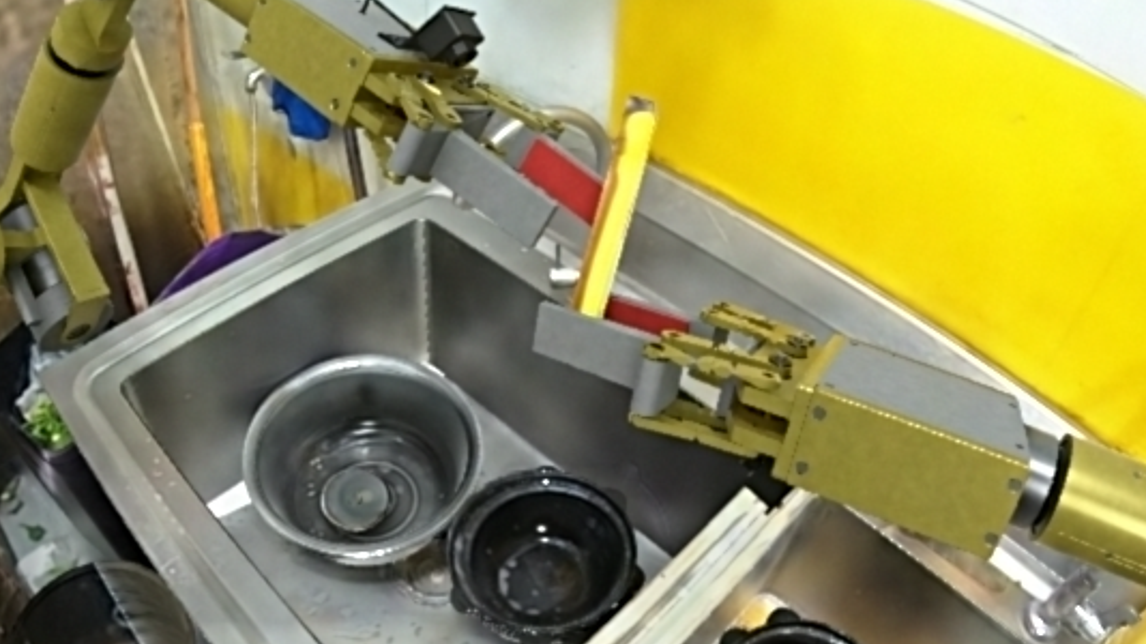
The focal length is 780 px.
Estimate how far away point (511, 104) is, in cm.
40.3
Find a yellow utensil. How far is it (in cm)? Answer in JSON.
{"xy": [634, 149], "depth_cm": 32.0}
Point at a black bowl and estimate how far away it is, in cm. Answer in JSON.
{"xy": [571, 539], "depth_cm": 87.5}
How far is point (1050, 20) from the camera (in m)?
0.41
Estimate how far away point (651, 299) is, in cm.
81.7
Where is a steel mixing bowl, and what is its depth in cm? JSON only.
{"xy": [402, 426], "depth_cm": 99.0}
